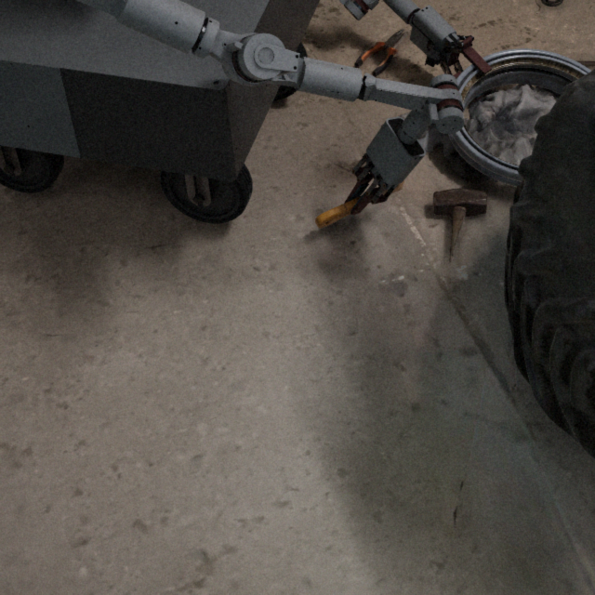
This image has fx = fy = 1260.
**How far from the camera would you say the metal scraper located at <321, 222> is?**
about 2.28 m

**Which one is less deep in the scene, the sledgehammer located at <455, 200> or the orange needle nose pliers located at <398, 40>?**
the sledgehammer

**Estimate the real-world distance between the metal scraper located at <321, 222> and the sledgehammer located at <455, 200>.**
about 0.25 m

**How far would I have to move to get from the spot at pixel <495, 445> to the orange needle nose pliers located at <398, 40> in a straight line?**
about 1.06 m

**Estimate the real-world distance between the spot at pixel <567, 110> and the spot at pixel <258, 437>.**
about 0.70 m

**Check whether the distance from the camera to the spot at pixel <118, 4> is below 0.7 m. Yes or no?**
no

